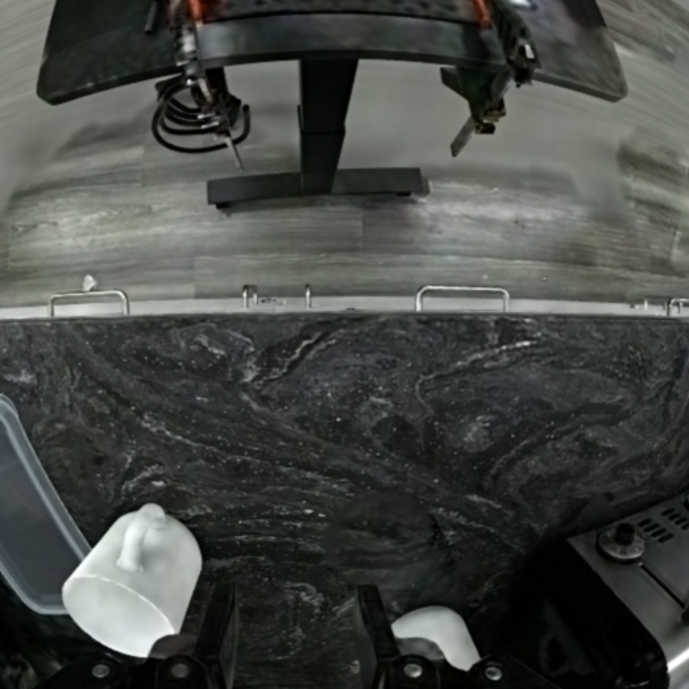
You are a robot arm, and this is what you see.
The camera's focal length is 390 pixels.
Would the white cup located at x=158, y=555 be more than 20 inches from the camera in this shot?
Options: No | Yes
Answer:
No
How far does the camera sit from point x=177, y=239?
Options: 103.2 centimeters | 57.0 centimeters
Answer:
103.2 centimeters
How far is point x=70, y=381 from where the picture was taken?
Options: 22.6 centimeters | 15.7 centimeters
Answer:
22.6 centimeters
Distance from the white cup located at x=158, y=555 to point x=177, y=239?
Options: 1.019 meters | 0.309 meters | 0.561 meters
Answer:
1.019 meters
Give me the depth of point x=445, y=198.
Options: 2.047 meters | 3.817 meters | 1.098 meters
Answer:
1.098 meters
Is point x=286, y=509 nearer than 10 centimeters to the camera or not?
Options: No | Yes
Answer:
No
